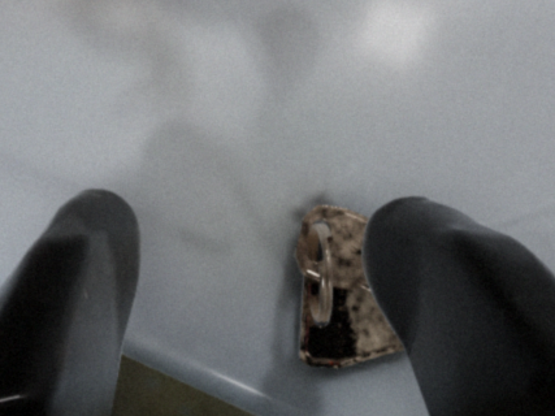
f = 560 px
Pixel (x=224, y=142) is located 0.05 m from the end effector's fingertips.
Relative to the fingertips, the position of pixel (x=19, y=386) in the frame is lower.
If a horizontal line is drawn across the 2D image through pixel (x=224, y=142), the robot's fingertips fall below it.
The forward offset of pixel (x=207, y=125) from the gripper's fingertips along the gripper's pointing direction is 0.06 m.
